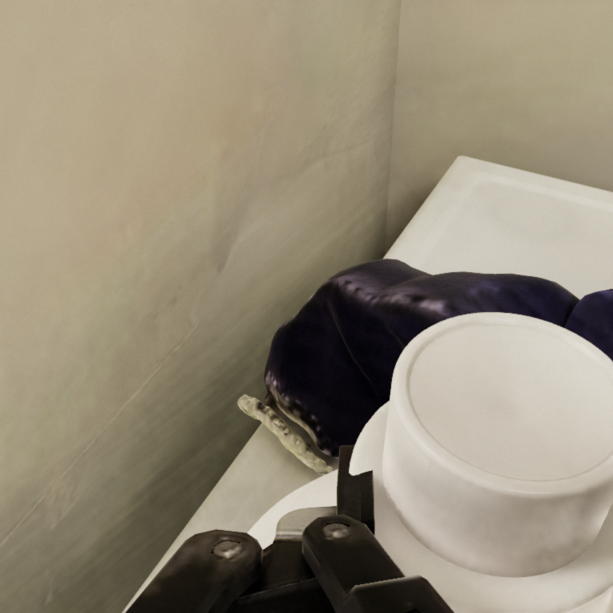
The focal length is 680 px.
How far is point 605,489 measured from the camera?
11.5cm

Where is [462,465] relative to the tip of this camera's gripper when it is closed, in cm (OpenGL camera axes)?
(-1.4, 1.5, 5.1)

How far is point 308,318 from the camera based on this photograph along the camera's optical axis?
1.604 feet

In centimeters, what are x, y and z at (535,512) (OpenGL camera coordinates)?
(3.8, -3.5, -11.4)

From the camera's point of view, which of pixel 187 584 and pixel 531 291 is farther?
pixel 531 291

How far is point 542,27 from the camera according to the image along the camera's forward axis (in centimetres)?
74.2

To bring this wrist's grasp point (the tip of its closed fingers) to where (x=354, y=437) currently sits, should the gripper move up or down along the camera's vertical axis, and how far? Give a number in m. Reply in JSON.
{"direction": "down", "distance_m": 0.046}

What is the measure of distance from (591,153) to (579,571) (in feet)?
2.52

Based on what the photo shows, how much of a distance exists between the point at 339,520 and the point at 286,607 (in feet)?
0.06

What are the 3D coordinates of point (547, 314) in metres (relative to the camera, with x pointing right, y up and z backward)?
(0.141, -0.004, -0.399)

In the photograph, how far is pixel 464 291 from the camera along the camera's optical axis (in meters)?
0.41

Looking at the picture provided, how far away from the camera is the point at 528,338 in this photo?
0.460 ft

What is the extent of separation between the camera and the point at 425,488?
0.12 metres

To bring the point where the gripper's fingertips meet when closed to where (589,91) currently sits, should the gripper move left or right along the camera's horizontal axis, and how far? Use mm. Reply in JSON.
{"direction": "right", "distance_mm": 274}

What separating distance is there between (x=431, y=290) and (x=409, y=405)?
0.29 meters

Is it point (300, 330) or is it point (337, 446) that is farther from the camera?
point (300, 330)

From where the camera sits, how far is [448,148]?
89.2cm

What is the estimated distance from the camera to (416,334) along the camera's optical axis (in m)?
0.39

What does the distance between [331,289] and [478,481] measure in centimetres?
35.0

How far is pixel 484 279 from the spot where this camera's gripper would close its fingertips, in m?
0.28

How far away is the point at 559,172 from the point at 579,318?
50.5cm

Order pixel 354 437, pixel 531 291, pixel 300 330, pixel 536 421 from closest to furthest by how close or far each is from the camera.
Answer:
pixel 536 421
pixel 531 291
pixel 354 437
pixel 300 330

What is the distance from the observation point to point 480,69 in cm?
80.5

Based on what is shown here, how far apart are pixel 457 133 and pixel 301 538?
32.03 inches

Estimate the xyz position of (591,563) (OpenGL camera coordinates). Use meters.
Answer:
(0.054, -0.049, -0.130)

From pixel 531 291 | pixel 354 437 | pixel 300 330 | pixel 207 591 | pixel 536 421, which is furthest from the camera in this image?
pixel 300 330

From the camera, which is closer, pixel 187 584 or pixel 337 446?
pixel 187 584
